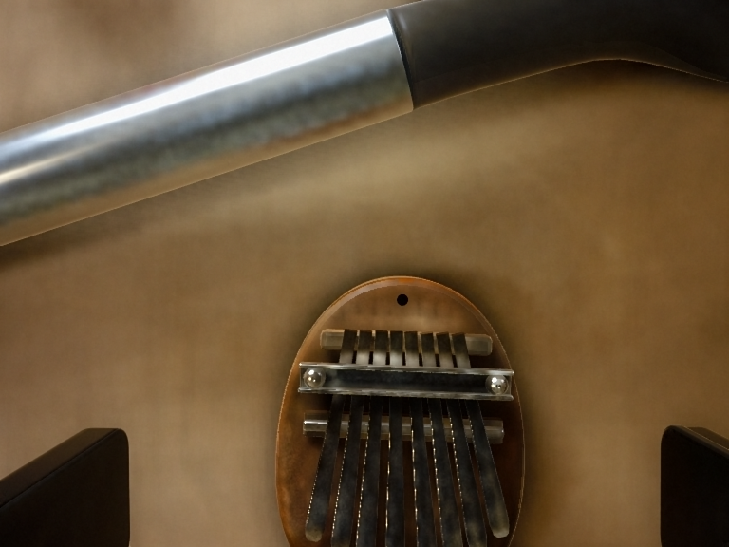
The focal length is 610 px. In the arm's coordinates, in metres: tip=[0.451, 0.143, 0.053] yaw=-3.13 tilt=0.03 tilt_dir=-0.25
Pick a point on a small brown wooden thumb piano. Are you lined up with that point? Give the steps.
Small brown wooden thumb piano: at (411, 424)
Where the gripper would land: (390, 451)
Gap right in the picture: about 0.004 m
Gap up in the picture: about 0.005 m
Picture right, in the arm's axes = (cos(yaw), sin(yaw)) = (cos(-3.13), sin(-3.13)) = (-1.000, -0.012)
Picture up, in the arm's axes = (-sin(yaw), cos(yaw)) = (0.012, -1.000)
Move = gap right * picture right + gap up * picture up = 0.004 * (-1.000, -0.012) + 0.005 * (0.012, -1.000) = (-0.004, -0.005) m
Target = tip + move = (0.451, 0.143) + (-0.004, -0.005) = (0.447, 0.138) m
Distance to move = sqrt((-0.004)^2 + (-0.005)^2) = 0.006 m
Lined up (within 0.02 m)? 0.006 < 0.02, so yes
